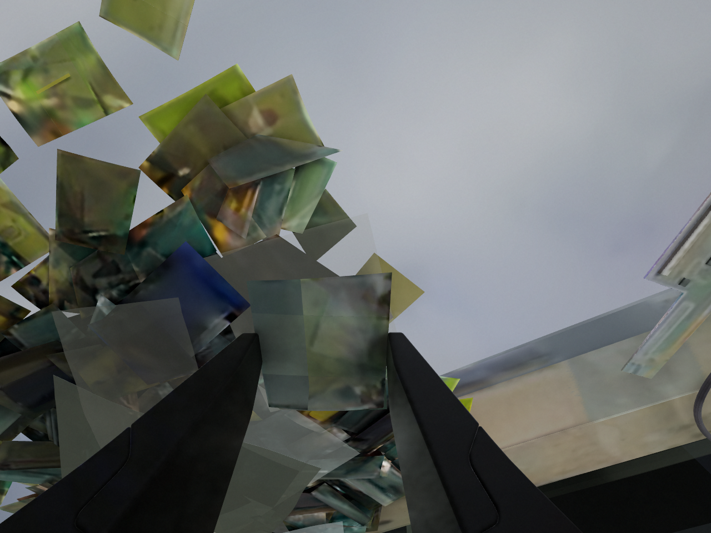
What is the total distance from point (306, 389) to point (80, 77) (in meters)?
0.137

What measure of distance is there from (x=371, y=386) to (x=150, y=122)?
0.413 feet

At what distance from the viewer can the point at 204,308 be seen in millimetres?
137

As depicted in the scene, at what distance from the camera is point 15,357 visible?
142 millimetres

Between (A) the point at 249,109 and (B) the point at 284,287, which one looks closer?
(B) the point at 284,287

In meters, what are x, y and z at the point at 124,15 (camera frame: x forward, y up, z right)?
(0.108, 0.085, -0.079)

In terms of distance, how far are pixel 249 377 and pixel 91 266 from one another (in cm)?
10.6

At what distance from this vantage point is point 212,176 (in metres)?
0.125

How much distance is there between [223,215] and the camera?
12.9cm

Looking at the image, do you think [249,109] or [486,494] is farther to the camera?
[249,109]

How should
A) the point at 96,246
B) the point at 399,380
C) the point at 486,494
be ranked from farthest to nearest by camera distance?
1. the point at 96,246
2. the point at 399,380
3. the point at 486,494

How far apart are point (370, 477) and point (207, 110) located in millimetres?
203

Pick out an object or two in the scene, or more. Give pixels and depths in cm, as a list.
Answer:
- mottled green flat rectangle (52,84): 11.6 cm
- grey-green flat rectangle (325,372): 9.2 cm

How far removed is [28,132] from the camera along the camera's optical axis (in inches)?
4.82

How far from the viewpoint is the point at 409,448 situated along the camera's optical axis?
64 millimetres

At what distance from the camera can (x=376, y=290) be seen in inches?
3.22

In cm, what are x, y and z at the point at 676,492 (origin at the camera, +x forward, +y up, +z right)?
(26.1, -18.6, 26.4)

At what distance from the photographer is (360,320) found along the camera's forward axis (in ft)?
0.279
